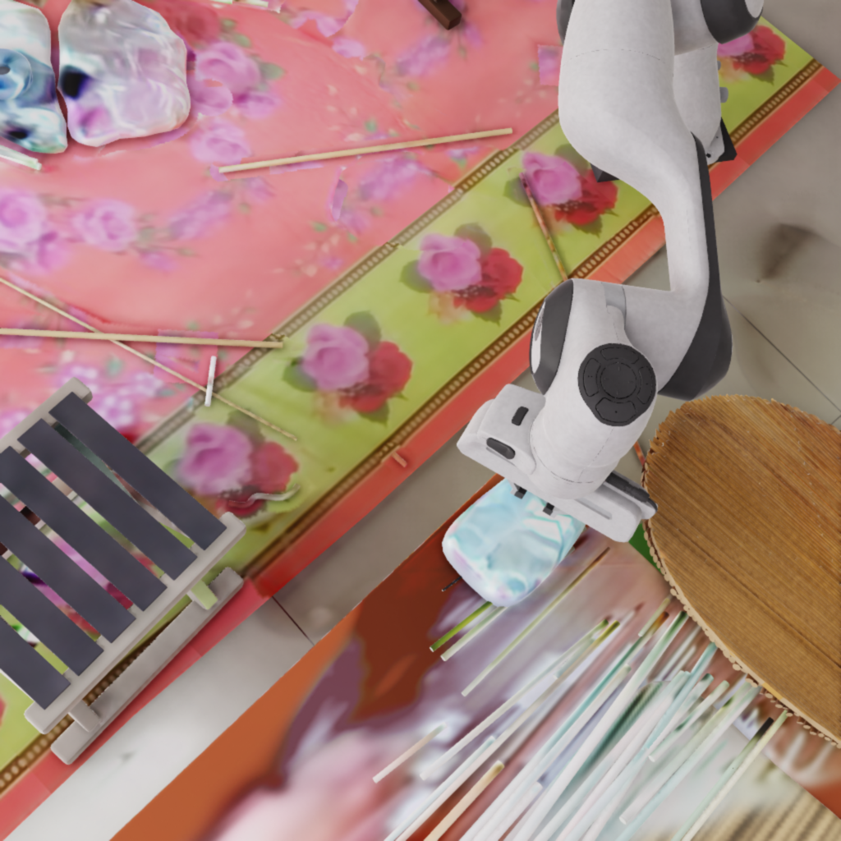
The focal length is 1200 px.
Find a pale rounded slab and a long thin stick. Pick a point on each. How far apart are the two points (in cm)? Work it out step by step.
Pale rounded slab: pixel (129, 89), depth ≈ 175.7 cm
Long thin stick: pixel (498, 132), depth ≈ 186.8 cm
Difference across the image ≈ 54.9 cm
Depth difference = 186.8 - 175.7 = 11.1 cm
Straight-line distance = √(difference across the image² + depth difference²) = √(54.9² + 11.1²) = 56.0 cm
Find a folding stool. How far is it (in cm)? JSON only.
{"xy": [66, 445], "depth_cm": 132.1}
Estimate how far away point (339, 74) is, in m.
1.878
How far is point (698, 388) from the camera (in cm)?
110.5
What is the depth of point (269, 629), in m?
1.505
